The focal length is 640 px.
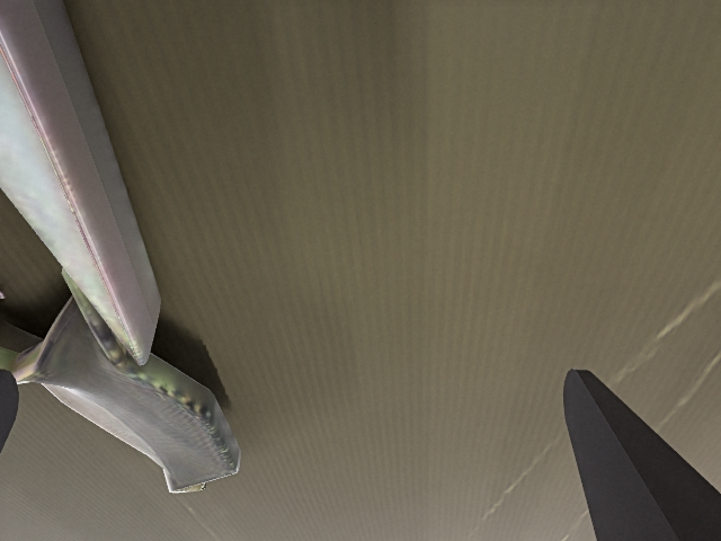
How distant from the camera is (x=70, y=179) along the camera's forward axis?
111 mm

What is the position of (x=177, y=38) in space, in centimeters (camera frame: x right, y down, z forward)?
(-3.2, -4.1, 11.3)

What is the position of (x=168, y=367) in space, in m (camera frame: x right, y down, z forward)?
(-0.050, 0.025, 0.167)

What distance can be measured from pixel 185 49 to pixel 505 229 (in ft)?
0.265

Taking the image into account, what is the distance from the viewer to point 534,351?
194mm

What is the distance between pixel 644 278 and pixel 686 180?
3.5 centimetres

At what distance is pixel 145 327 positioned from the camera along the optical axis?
0.516 ft

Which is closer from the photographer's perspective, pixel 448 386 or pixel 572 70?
pixel 572 70

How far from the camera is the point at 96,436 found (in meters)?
0.246

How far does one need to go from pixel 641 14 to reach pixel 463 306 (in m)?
0.088

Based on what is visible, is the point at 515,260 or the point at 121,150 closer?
the point at 121,150

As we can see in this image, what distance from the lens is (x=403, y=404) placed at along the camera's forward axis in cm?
22.2

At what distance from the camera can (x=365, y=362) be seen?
200mm

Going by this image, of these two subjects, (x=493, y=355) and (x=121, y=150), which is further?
(x=493, y=355)

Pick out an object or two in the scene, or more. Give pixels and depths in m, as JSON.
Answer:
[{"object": "metal spring clamp", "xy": [115, 298], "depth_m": 0.137}]

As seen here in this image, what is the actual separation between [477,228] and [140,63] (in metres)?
0.081

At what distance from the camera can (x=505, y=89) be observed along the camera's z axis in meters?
0.121

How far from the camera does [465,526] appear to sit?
32.7cm
